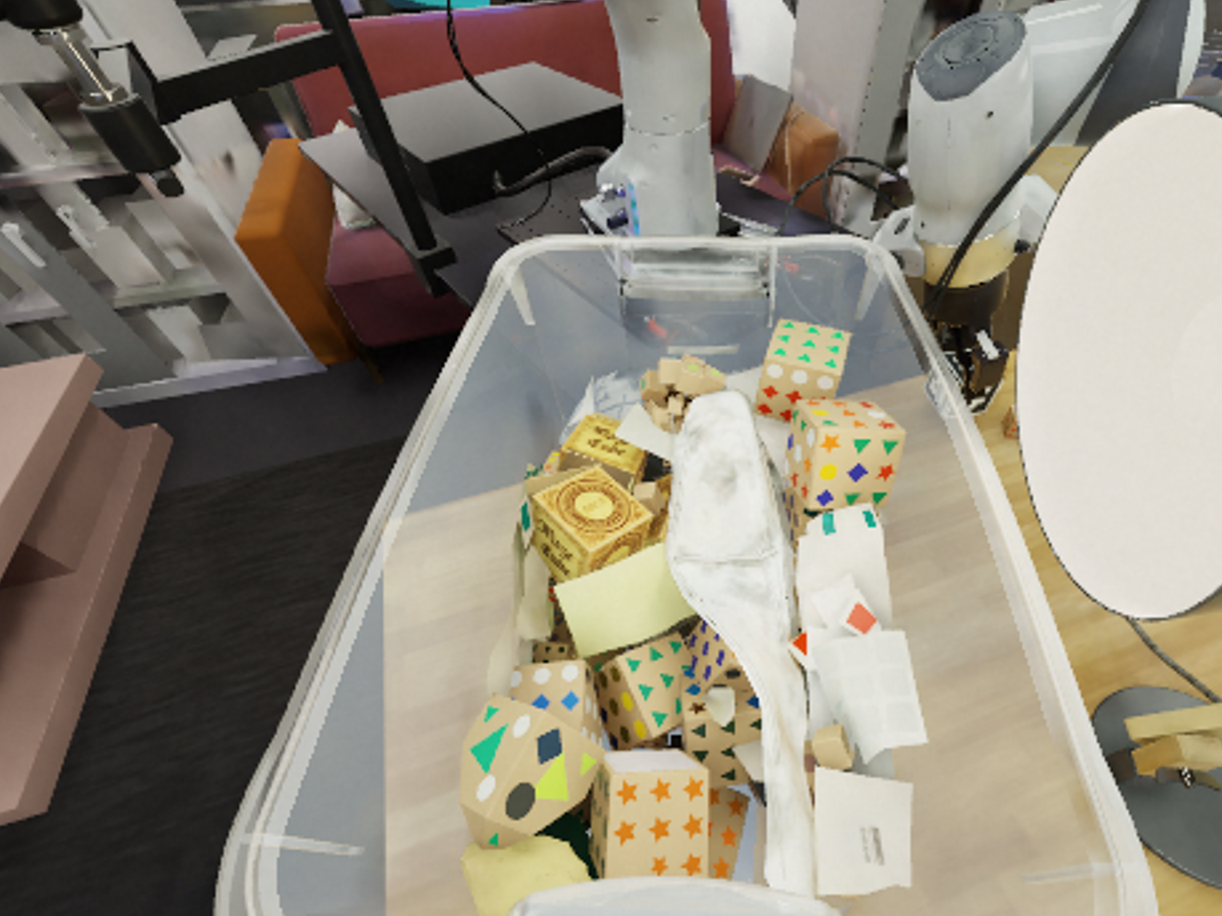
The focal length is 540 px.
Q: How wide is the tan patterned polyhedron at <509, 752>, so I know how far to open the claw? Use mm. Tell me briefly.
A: Somewhere near 68 millimeters.
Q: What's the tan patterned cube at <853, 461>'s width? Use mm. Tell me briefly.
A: Best guess: 77 millimeters.
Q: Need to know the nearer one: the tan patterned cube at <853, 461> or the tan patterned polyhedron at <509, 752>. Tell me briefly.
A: Going with the tan patterned polyhedron.
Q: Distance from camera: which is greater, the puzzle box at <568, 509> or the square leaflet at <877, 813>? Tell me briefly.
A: Probably the puzzle box.
